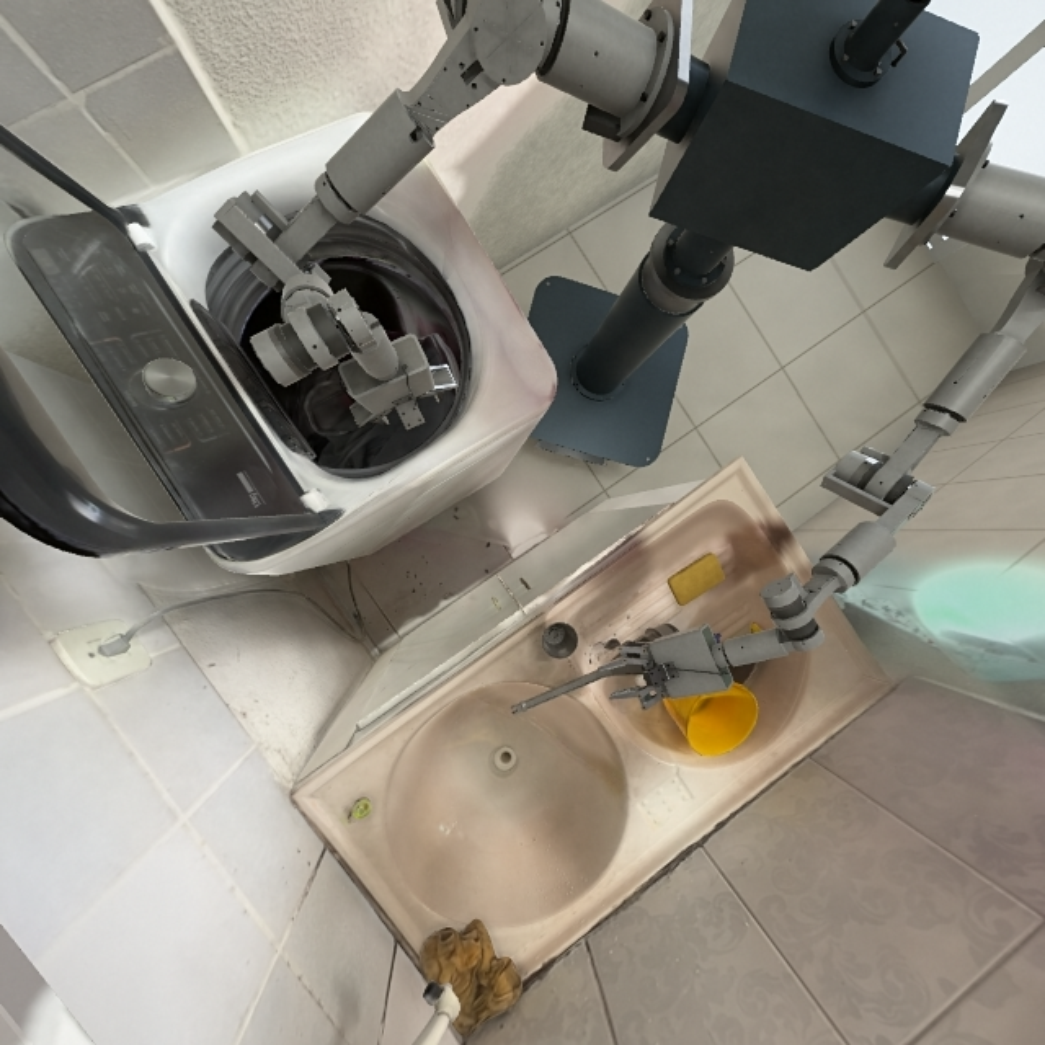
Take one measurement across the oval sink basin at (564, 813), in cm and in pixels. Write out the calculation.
Actual size: about 46.1 cm
Opposite edges: (399, 876), (612, 734)
Size in pixels = sqrt((612 - 399)^2 + (876 - 734)^2) = 256 px
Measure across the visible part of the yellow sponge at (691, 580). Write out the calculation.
Actual size: about 11.7 cm
Opposite edges: (672, 593), (719, 564)
Size in pixels = sqrt((719 - 672)^2 + (593 - 564)^2) = 55 px
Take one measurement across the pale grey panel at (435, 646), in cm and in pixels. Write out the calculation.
Actual size: about 38.3 cm
Opposite edges: (373, 690), (510, 594)
Size in pixels = sqrt((510 - 373)^2 + (690 - 594)^2) = 167 px
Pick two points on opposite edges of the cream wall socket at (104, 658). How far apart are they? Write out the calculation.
Actual size: about 8.7 cm
Opposite edges: (88, 625), (116, 682)
Size in pixels = sqrt((116 - 88)^2 + (682 - 625)^2) = 64 px
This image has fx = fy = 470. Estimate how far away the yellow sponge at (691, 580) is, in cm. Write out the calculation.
Distance from the camera = focal length * actual size / size in pixels = 470 * 11.7 / 55 = 100.0 cm
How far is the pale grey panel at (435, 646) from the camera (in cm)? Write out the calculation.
Distance from the camera = focal length * actual size / size in pixels = 470 * 38.3 / 167 = 107.8 cm
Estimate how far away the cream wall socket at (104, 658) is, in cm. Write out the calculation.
Distance from the camera = focal length * actual size / size in pixels = 470 * 8.7 / 64 = 63.9 cm
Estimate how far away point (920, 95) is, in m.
0.517
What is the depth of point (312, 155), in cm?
75.1
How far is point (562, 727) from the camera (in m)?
1.058
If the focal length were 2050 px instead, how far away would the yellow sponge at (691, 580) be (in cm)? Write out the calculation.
Distance from the camera = focal length * actual size / size in pixels = 2050 * 11.7 / 55 = 436.1 cm
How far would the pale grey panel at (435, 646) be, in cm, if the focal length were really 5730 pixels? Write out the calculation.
Distance from the camera = focal length * actual size / size in pixels = 5730 * 38.3 / 167 = 1314.1 cm
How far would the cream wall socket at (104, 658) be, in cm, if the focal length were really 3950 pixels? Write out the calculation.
Distance from the camera = focal length * actual size / size in pixels = 3950 * 8.7 / 64 = 537.0 cm
